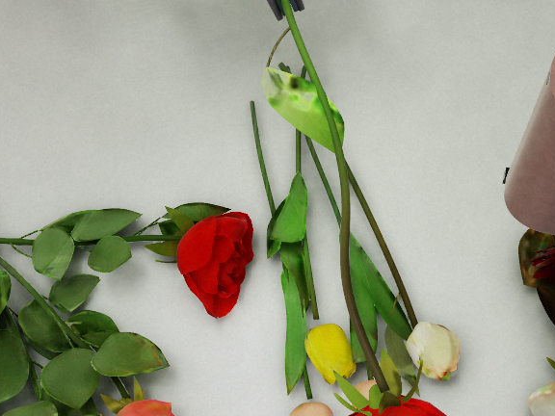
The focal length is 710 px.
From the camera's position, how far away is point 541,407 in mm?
478

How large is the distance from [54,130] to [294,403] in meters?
0.320

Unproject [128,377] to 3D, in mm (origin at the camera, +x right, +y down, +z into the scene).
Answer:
(-113, 129, 535)

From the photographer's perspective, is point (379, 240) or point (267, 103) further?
point (267, 103)

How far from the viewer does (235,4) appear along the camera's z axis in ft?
2.179

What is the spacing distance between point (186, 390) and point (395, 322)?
0.534 ft

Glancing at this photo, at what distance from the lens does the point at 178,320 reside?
21.63 inches

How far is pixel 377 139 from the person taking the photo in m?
0.594

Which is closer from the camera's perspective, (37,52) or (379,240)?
(379,240)

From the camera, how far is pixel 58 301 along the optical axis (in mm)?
555

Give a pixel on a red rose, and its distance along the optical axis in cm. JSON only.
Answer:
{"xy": [316, 120], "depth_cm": 42.6}

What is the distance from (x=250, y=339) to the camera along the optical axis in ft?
1.766

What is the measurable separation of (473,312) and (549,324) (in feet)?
0.173

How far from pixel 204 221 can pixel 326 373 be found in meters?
0.142

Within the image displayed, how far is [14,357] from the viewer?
20.49 inches

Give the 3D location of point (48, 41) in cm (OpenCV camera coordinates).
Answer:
(-21.8, -15.9, 67.0)

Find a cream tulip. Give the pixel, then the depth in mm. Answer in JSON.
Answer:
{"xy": [437, 359], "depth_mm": 491}

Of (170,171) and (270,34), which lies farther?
(270,34)

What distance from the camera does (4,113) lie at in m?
0.643

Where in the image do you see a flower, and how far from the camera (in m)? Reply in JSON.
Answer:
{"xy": [294, 366], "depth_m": 0.517}
